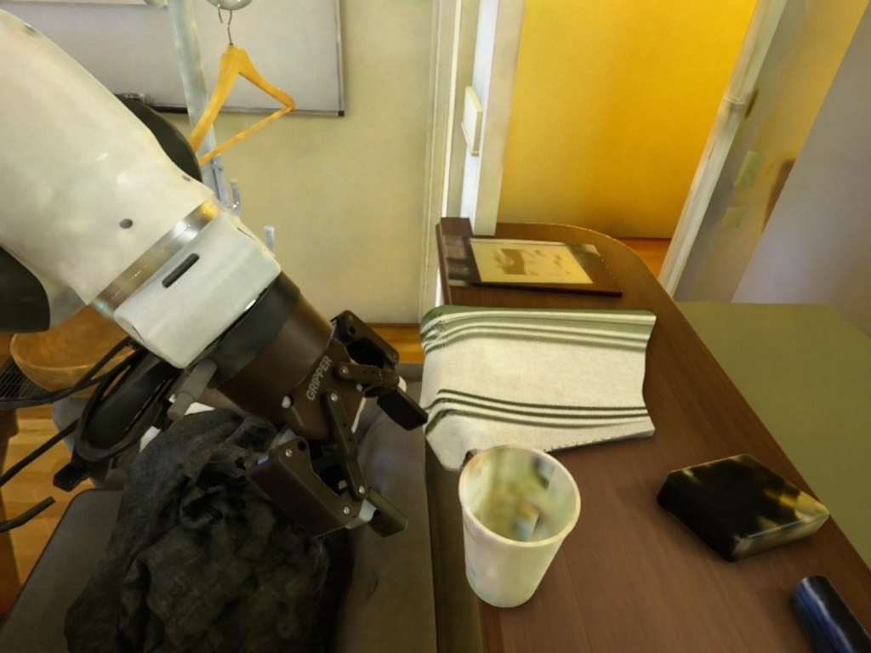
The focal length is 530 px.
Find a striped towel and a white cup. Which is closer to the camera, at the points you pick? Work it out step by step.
Striped towel: pixel (555, 408), depth ≈ 59.4 cm
White cup: pixel (520, 533), depth ≈ 46.0 cm
Depths: 46.0 < 59.4
Closer to the camera: white cup
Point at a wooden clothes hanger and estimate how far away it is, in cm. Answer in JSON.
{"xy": [239, 59], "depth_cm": 92.5}
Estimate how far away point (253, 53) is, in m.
1.782
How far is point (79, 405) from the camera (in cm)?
108.6
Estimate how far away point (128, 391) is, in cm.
30.3
